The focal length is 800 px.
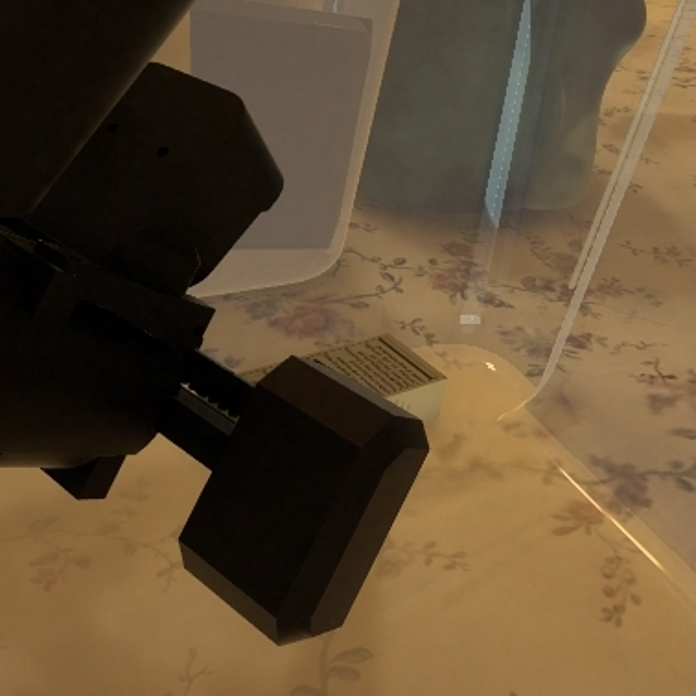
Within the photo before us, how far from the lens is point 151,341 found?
0.214 m

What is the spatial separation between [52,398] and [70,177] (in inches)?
2.33

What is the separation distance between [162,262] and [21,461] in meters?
0.058

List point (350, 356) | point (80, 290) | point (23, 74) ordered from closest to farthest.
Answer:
point (23, 74) → point (80, 290) → point (350, 356)

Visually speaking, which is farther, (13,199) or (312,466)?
(312,466)

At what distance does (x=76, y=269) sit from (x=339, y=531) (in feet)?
0.277

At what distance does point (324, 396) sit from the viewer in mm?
199

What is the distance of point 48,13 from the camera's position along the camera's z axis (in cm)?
12.1

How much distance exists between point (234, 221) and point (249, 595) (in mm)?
94

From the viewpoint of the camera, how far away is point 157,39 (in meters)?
0.140

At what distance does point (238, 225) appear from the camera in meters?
0.218

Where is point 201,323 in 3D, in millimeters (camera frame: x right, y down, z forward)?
(-39, -7, 216)

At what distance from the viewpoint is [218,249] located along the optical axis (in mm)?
216

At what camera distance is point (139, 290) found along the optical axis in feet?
0.639

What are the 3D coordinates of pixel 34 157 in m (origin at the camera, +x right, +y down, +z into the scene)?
(-0.054, -0.033, 0.138)

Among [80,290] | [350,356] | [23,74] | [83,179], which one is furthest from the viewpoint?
[350,356]

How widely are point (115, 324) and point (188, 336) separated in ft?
0.066

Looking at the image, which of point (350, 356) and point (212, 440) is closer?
point (212, 440)

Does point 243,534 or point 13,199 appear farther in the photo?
point 243,534

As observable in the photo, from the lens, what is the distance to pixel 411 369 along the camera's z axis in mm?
368

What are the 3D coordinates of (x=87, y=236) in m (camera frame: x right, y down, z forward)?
(-0.063, -0.027, 0.196)

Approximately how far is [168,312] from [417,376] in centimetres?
17.8

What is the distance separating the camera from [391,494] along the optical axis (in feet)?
0.657
